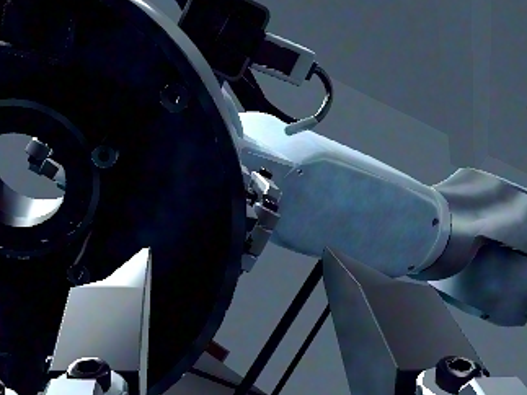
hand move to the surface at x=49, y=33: Left 0.040 m, up 0.041 m and forward 0.032 m.
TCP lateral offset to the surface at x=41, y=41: Left 0.042 m.
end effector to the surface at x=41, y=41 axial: 0.030 m.
